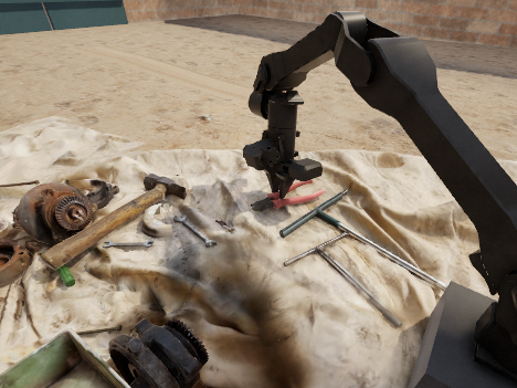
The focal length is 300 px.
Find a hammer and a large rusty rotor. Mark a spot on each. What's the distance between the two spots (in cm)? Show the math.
Hammer: at (98, 230), depth: about 53.0 cm
Large rusty rotor: at (56, 203), depth: about 50.5 cm
Gap in the image plane: about 7.2 cm
Depth gap = 53.0 - 50.5 = 2.5 cm
Straight-line distance = sqrt(gap in the image plane^2 + depth gap^2) = sqrt(7.2^2 + 2.5^2) = 7.6 cm
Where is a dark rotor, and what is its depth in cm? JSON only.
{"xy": [167, 358], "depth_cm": 29.1}
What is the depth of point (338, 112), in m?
1.176
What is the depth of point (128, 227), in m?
0.577
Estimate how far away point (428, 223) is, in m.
0.565
